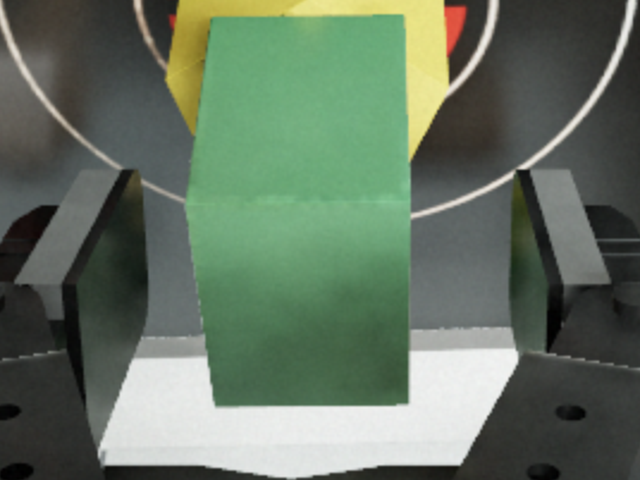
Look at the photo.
Seen from the camera, of the point at [431, 237] and the point at [201, 199] the further one is the point at [431, 237].
The nearer to the camera, of the point at [161, 364] and the green block at [275, 185], is the green block at [275, 185].
From the viewpoint of this photo, the point at [622, 328] is fourteen centimetres away.
Seen from the camera, the point at [349, 445] lies at a depth of thirty-three centimetres.
